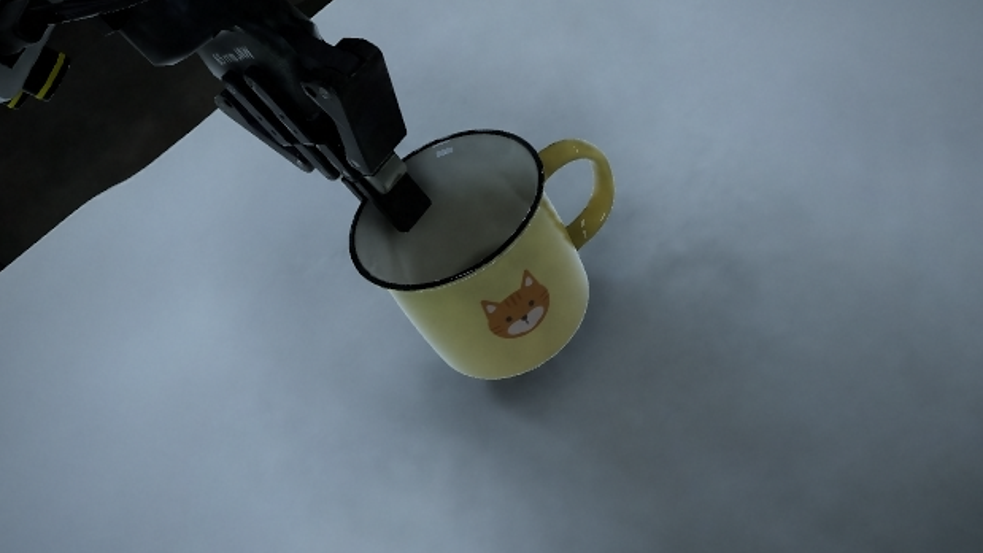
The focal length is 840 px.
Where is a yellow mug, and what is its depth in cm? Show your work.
Location: (486, 291)
Endpoints: (412, 323), (592, 143)
Apparent size = sqrt((592 - 412)^2 + (323 - 143)^2) = 255 px
True size ≈ 11.8 cm
Distance from the camera = focal length * true size / apparent size = 840 * 11.8 / 255 = 38.9 cm
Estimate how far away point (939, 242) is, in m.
0.372
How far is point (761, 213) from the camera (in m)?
0.429
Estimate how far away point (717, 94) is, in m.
0.505
